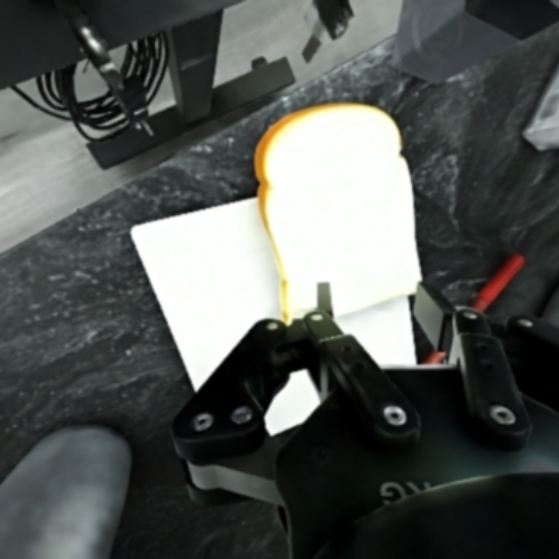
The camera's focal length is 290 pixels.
| depth at the point at 315,253 | 19 centimeters. |
| TCP-closest the red marker at 488,289 or the bread slice at 340,220 | The bread slice. |
| end effector lateral offset to the point at 315,253 | Left: 3 centimeters. |
